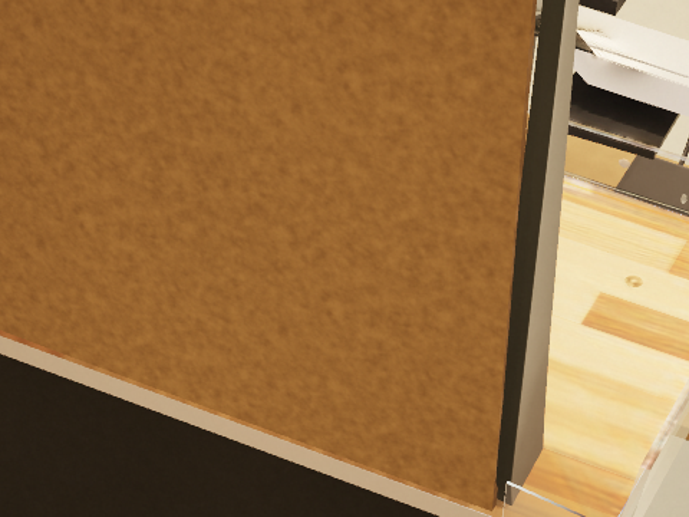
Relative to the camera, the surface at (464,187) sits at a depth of 117 cm.
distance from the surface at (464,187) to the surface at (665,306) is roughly 26 cm
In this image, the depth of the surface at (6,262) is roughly 133 cm.
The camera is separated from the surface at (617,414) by 134 cm.
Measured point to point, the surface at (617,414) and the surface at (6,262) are 30 cm apart.
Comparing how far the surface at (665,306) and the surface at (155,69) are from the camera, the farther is the surface at (665,306).
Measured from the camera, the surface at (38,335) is 135 cm away.
